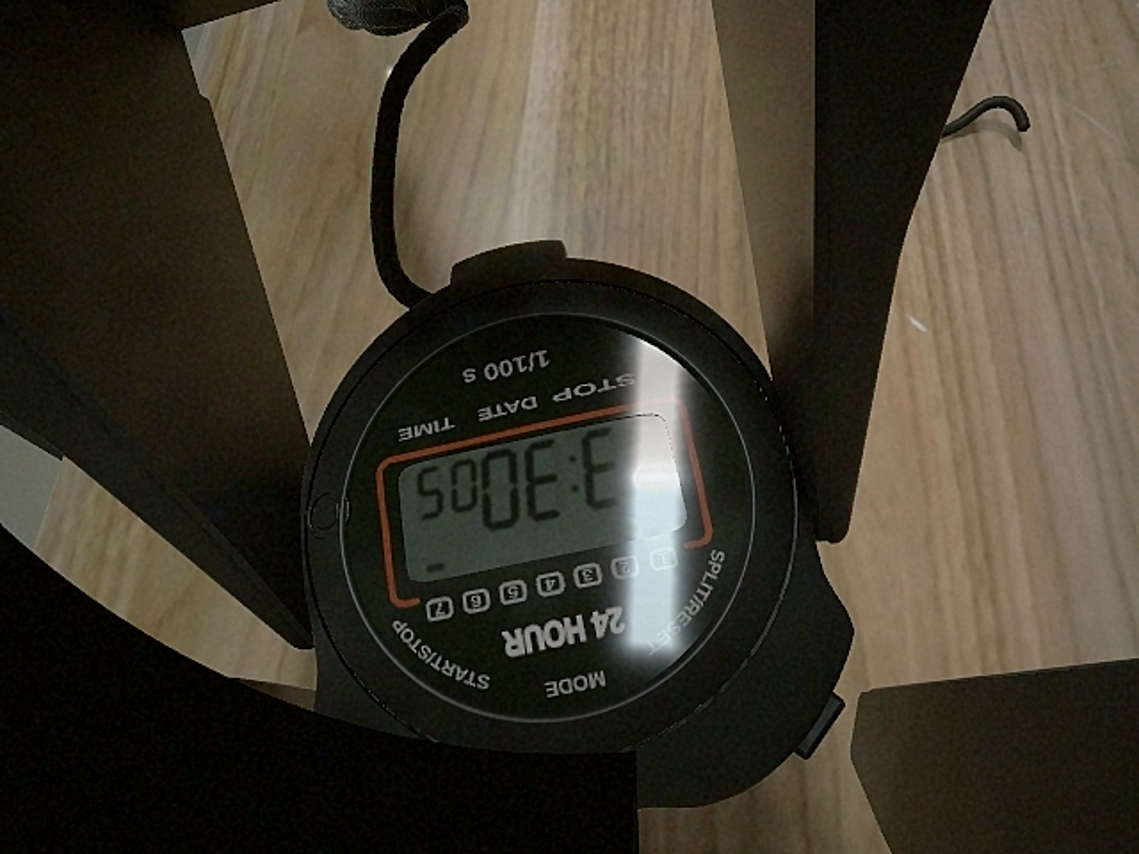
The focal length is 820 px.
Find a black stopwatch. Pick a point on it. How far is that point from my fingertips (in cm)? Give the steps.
Where the fingertips would meet: pixel (591, 720), depth ~ 11.7 cm
Black stopwatch: pixel (636, 458), depth ~ 9.1 cm
Forward = object depth - fingertip depth = 9.1 - 11.7 = -2.6 cm
Right of the fingertips ~ 0.4 cm
Down from the fingertips ~ -3.8 cm
Distance = sqrt(forward**2 + right**2 + down**2) = sqrt((-2.6)**2 + 0.4**2 + (-3.8)**2) = 4.6 cm
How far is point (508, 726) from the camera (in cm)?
8.3
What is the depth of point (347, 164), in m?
0.249
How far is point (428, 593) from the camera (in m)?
0.089
